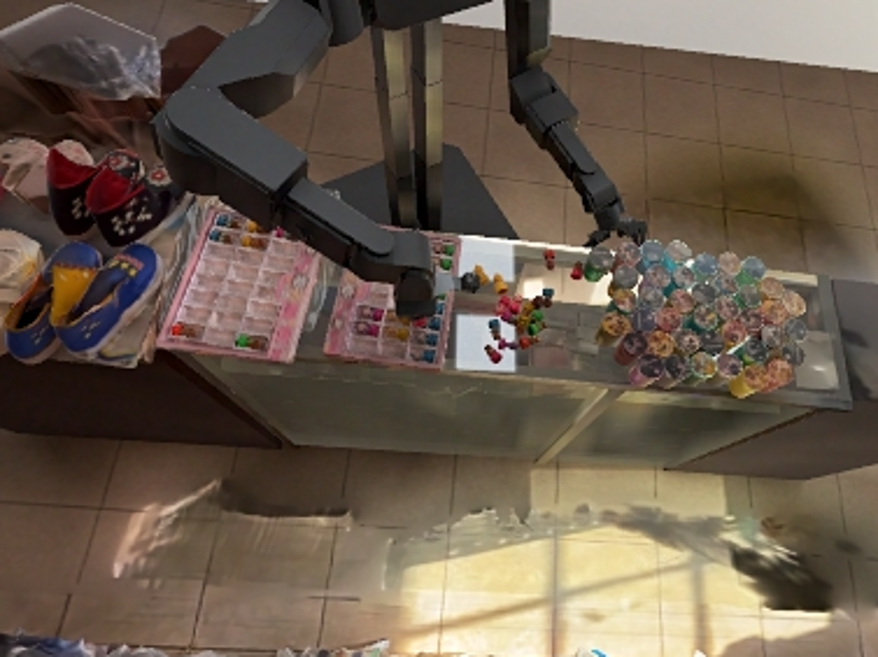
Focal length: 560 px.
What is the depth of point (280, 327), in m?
0.983
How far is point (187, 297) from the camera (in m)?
0.984
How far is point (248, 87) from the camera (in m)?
0.776
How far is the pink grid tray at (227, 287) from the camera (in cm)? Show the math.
Real size ≈ 23.0 cm
Edge pixels: (181, 275), (307, 311)
Size in pixels = √((307 − 181)² + (311 − 275)²) = 131 px
Distance from the camera = focal length × real size / size in pixels = 560 × 23.0 / 131 = 98.3 cm
